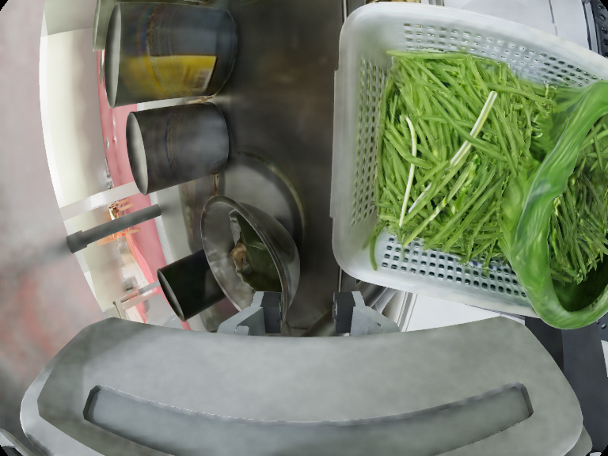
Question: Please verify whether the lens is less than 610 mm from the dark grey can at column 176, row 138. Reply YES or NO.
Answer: YES

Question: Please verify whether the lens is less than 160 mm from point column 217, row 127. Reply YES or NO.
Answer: NO

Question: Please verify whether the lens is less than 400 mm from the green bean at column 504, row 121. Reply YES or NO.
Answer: YES

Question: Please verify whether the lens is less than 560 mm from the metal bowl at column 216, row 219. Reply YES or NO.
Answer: YES

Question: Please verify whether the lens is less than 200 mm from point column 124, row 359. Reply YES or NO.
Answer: YES

